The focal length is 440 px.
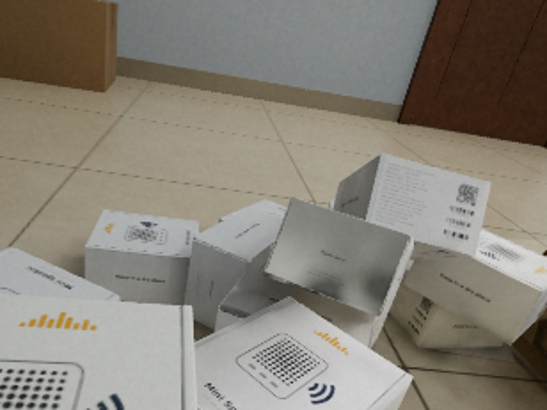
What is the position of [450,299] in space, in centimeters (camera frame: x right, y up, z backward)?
(24.8, -13.6, -63.0)

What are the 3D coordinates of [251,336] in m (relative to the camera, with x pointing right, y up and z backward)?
(-0.018, -0.109, -0.348)

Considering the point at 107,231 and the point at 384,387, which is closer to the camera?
the point at 384,387

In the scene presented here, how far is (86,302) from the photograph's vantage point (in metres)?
0.214

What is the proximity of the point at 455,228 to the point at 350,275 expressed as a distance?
0.147 metres

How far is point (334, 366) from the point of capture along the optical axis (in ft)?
1.103

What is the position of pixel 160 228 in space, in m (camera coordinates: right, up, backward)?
(-0.180, -0.038, -0.681)

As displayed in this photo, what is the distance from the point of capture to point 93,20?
1.863 meters

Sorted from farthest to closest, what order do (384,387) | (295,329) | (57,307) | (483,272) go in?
(483,272), (295,329), (384,387), (57,307)

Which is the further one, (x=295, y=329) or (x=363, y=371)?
(x=295, y=329)

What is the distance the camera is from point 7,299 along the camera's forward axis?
203mm

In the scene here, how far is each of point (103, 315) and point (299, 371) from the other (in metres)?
0.170

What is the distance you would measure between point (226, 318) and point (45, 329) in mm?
275

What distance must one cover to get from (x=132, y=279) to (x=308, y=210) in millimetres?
300

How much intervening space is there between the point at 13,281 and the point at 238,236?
0.315 m

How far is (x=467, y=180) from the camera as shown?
0.518 m

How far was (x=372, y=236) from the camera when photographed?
443 millimetres

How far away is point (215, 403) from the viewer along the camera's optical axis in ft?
0.900

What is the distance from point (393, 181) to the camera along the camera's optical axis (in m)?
0.505

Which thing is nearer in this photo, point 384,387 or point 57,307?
point 57,307

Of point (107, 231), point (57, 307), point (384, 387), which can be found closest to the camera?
point (57, 307)

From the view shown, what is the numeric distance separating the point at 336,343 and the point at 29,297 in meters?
0.247

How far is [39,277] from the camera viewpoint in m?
0.359
